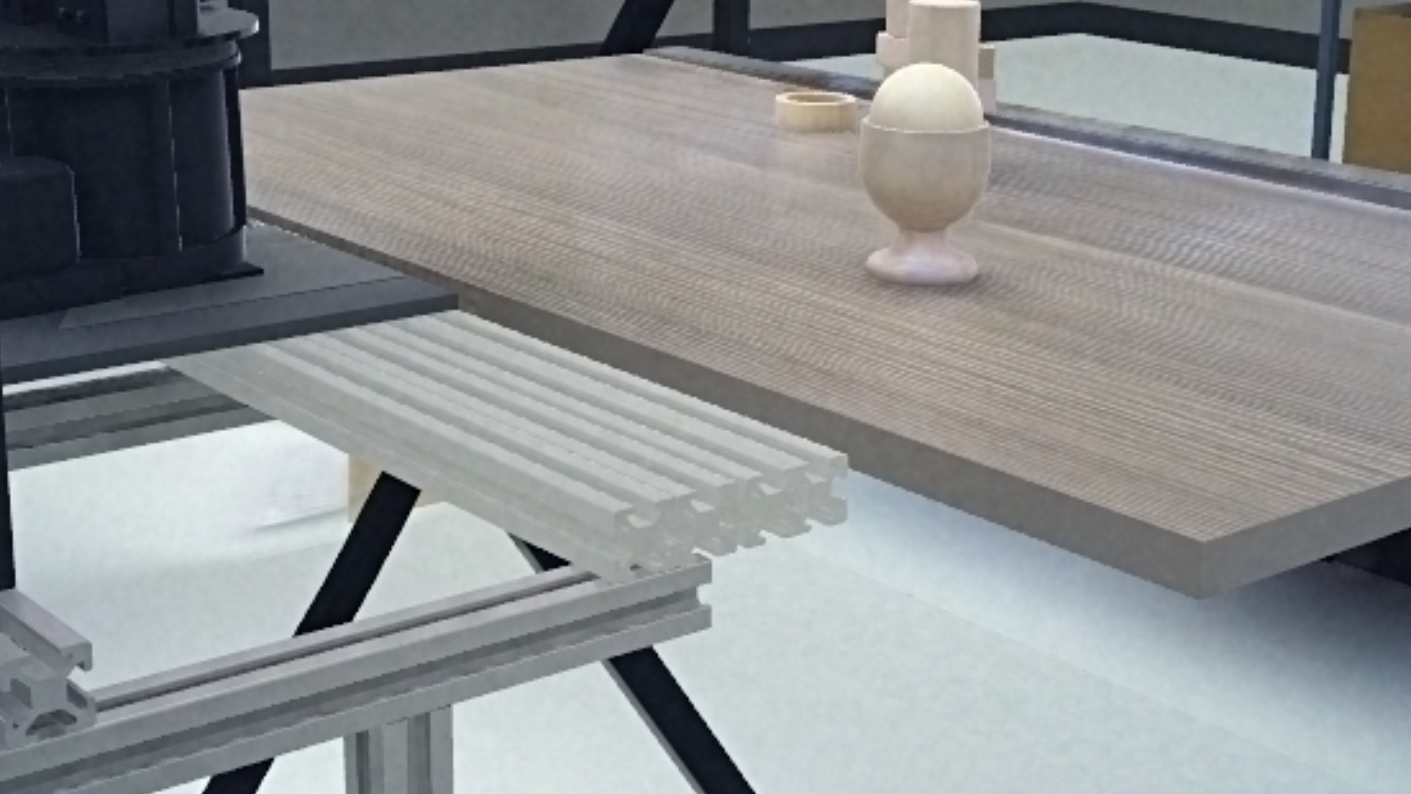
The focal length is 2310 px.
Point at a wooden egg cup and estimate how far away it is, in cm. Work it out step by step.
Pixel: (902, 183)
Endpoints: (919, 286), (925, 130)
Size in pixels = √((925 - 919)² + (286 - 130)²) = 156 px
Real size ≈ 5.8 cm
Depth = focal length × real size / size in pixels = 2310 × 5.8 / 156 = 85.9 cm
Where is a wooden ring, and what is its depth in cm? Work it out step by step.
Pixel: (805, 111)
Endpoints: (776, 112), (854, 112)
Size in pixels = 854 - 776 = 78 px
Real size ≈ 4.0 cm
Depth = focal length × real size / size in pixels = 2310 × 4.0 / 78 = 118.5 cm
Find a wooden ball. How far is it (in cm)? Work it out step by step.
Pixel: (912, 93)
Endpoints: (873, 97), (977, 97)
Size in pixels = 977 - 873 = 104 px
Real size ≈ 3.8 cm
Depth = focal length × real size / size in pixels = 2310 × 3.8 / 104 = 84.4 cm
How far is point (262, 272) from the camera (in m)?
0.799
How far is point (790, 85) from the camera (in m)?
1.322
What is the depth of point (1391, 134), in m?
2.547
